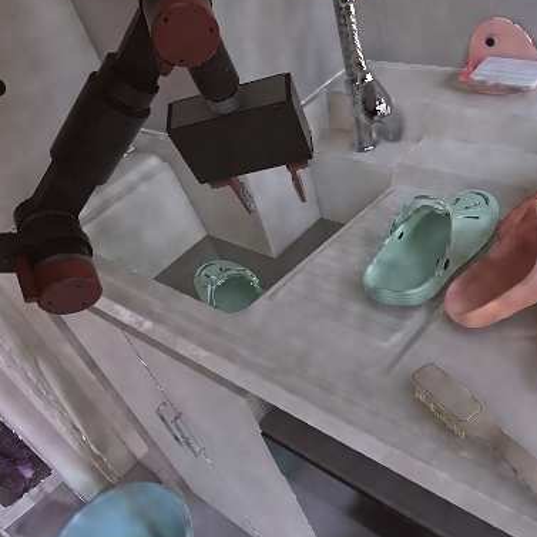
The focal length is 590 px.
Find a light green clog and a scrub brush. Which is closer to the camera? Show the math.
Light green clog: at (438, 255), depth ≈ 78.2 cm
Scrub brush: at (459, 416), depth ≈ 56.6 cm
Compare the depths: 56.6 < 78.2
Answer: scrub brush
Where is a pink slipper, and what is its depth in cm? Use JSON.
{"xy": [513, 278], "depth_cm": 64.7}
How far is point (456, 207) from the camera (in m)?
0.793
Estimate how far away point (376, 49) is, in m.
1.120
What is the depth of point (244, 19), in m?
0.929
